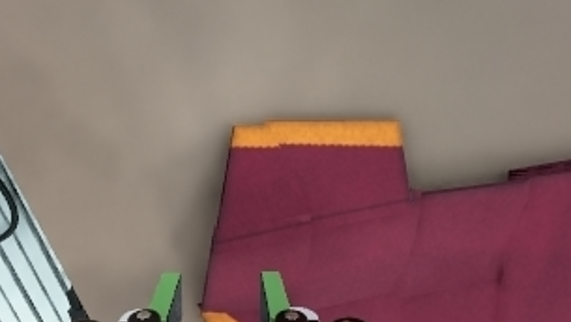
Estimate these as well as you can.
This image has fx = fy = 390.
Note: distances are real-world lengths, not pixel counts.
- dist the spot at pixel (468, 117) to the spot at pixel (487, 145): 1in
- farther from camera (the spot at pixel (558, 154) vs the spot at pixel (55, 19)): the spot at pixel (558, 154)
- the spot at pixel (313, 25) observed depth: 9in
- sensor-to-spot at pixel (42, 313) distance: 14in
